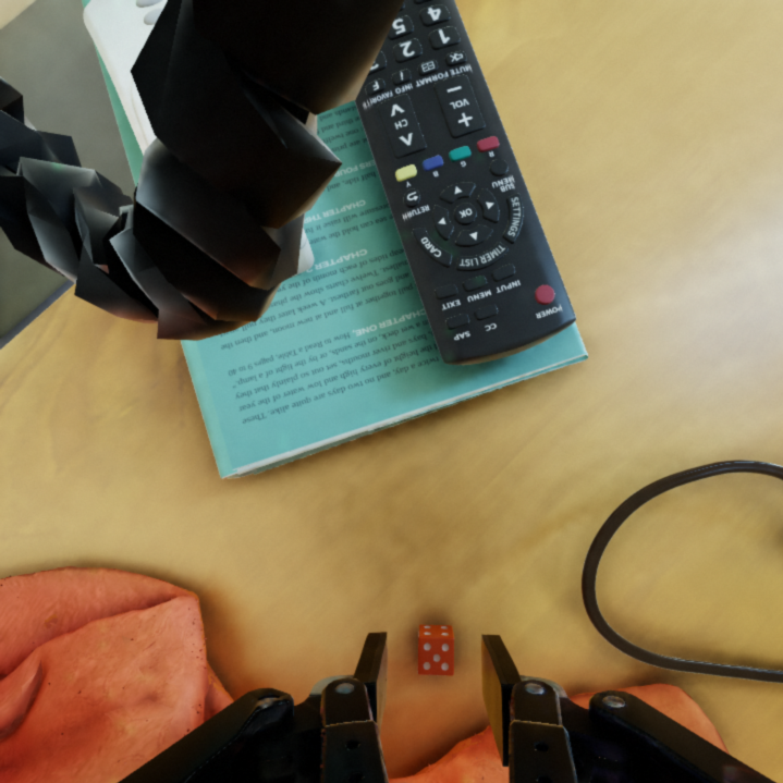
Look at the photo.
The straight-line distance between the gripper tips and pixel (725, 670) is 121mm.
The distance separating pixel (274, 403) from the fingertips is 116mm.
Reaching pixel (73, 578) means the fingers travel 155mm to the left, 21mm up and 27mm forward.
